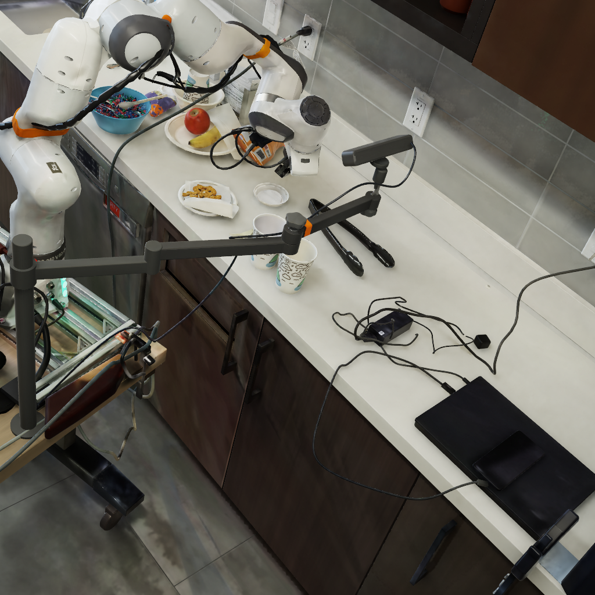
- How far is the white lid @ [277, 192] from me, looking through this camera? Round it.
- approx. 2.1 m
- Check whether the flat black box @ [515, 463] measures more than 0.05 m from side to side.
- yes
- Tell me the distance from the viewpoint to the blue bowl @ [115, 126]. Round it.
- approx. 2.1 m
